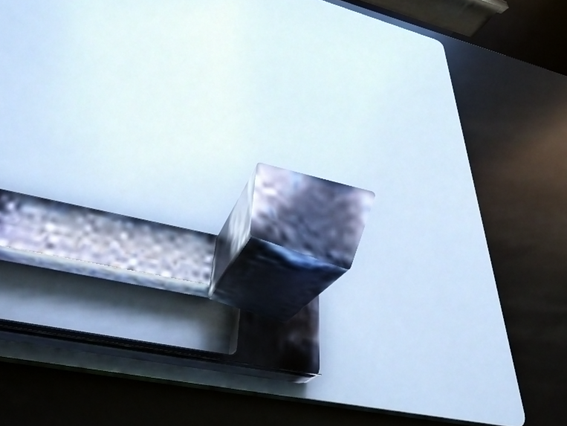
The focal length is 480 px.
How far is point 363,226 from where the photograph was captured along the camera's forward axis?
12.1 centimetres

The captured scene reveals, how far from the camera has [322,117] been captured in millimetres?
213

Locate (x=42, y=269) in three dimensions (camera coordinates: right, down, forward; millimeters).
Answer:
(-71, 17, 137)

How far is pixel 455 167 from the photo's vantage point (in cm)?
22.9

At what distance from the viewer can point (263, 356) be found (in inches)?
5.44

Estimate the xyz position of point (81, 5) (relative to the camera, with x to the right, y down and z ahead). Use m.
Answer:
(-0.084, -0.086, 0.195)

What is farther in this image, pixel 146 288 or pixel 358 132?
pixel 358 132

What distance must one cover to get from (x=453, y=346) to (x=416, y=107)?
0.391 ft

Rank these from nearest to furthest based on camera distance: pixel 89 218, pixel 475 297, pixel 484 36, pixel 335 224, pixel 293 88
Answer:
pixel 335 224, pixel 89 218, pixel 475 297, pixel 293 88, pixel 484 36

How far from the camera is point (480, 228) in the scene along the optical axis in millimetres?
214

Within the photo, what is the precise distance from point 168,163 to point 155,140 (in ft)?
0.035

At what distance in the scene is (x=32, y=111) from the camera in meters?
0.162

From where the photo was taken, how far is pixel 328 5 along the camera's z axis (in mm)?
259

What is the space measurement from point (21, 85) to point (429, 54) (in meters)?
0.207

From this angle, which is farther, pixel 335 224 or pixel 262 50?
pixel 262 50

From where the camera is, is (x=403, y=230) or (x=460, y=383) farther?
(x=403, y=230)

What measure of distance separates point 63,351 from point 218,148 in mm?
91

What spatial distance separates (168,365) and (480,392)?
0.109 metres

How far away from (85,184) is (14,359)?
0.058 metres

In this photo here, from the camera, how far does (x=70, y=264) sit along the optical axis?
0.439ft

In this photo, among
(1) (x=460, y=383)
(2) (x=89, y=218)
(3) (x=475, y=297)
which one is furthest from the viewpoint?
(3) (x=475, y=297)

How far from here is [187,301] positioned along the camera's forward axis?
14.9cm

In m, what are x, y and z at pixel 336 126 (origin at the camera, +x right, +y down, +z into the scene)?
(0.023, -0.038, 0.214)
